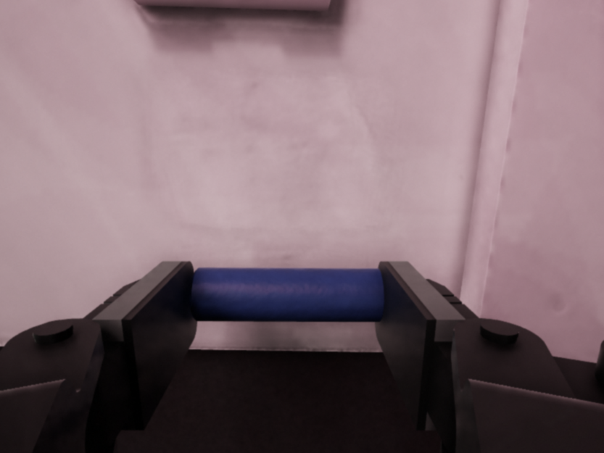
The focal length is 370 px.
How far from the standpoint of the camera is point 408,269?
0.088m

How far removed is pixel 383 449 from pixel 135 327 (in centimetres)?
12.9

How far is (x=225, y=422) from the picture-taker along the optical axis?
0.471ft

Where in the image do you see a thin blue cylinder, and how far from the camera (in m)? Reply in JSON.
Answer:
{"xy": [208, 298], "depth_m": 0.091}

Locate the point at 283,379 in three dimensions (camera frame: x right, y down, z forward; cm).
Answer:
(-0.7, 5.9, 14.0)

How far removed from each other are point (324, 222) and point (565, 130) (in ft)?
0.237

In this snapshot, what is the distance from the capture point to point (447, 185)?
0.121m

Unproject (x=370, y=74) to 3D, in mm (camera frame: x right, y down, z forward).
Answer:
(21, -46, 114)

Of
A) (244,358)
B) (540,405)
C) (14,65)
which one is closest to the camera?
(540,405)

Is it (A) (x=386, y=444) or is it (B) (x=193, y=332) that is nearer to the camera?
(B) (x=193, y=332)

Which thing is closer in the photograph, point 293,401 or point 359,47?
point 359,47

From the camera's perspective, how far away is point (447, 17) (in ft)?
0.366

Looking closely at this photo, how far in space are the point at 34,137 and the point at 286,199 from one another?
8.1 cm

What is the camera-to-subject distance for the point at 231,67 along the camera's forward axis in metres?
0.113

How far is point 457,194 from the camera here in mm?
122

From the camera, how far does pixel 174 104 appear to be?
0.114 meters

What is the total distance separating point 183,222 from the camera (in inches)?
4.77

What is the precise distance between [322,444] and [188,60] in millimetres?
149
